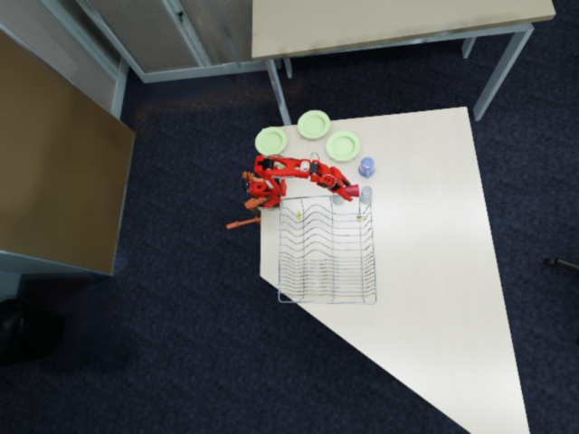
1. Which sits in front relative to the camera, the spot at pixel x=402, y=189 or the spot at pixel x=501, y=350? Answer in JSON.
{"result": "spot at pixel x=501, y=350"}
2. How far from the camera would you say the purple mug at pixel x=367, y=172 is (m)? Roughly is fine. Answer in JSON.
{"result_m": 1.2}
3. At what distance from the camera does the green plate at pixel x=310, y=129 appear (m)? Roughly is fine. Answer in JSON.
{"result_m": 1.3}
4. Hey, which is nearer the camera, the spot at pixel x=268, y=132 or the spot at pixel x=458, y=252? Answer in JSON.
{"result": "spot at pixel x=458, y=252"}
5. Determine whether the spot at pixel x=445, y=212 is positioned at a distance of less than 2 m from the camera. Answer in JSON.
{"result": true}
6. Say which is nearer to the lens: the spot at pixel x=436, y=113 or the spot at pixel x=374, y=338. Answer in JSON.
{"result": "spot at pixel x=374, y=338"}
7. what is distance between the purple mug at pixel x=367, y=172 and the spot at pixel x=445, y=212
In m, please. Roughly is fine. Answer in JSON.
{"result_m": 0.3}
